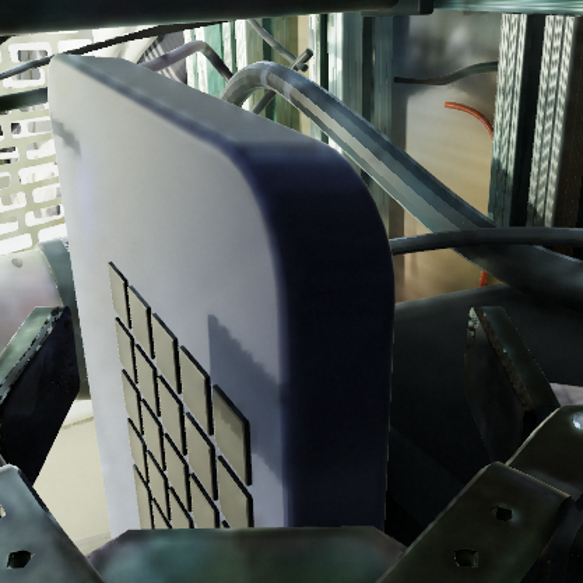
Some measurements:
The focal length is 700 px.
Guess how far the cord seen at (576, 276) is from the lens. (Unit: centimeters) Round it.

27 cm

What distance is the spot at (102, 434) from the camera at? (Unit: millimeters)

292 mm

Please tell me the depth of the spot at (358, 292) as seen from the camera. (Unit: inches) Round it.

5 in

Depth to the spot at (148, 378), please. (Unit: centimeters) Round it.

20 cm

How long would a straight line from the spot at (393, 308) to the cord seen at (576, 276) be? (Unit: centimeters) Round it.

17 cm

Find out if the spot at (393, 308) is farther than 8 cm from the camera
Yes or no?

Yes

